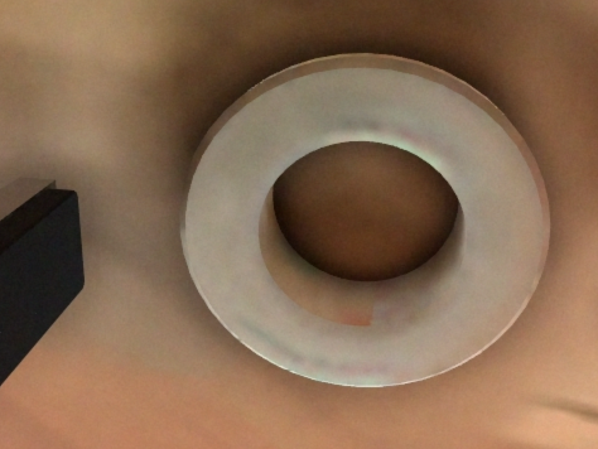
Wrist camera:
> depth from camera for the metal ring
I'd estimate 8.6 cm.
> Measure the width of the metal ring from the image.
I'd estimate 4.0 cm.
